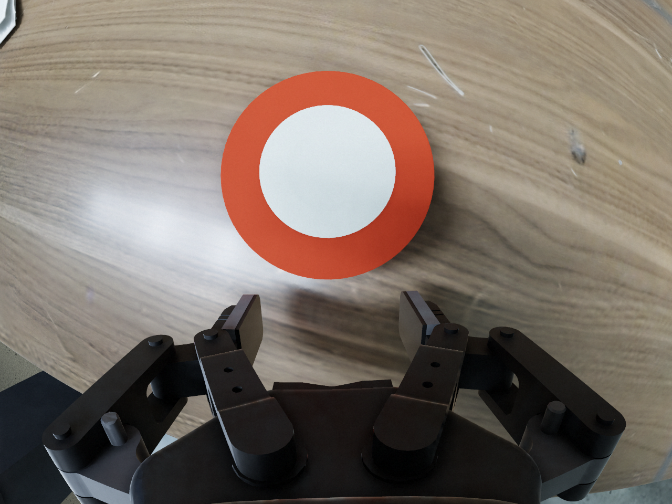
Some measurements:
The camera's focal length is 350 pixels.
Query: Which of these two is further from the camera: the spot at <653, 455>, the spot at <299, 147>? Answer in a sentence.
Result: Checking the spot at <653, 455> against the spot at <299, 147>, the farther from the camera turns out to be the spot at <653, 455>.
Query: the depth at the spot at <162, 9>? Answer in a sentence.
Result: The spot at <162, 9> lies at roughly 17 cm from the camera.
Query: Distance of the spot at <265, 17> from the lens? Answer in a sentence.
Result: Along the camera's viewing axis, the spot at <265, 17> is 18 cm out.
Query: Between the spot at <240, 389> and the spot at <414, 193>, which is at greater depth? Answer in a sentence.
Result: Depth comparison of the spot at <240, 389> and the spot at <414, 193>: the farther is the spot at <414, 193>.
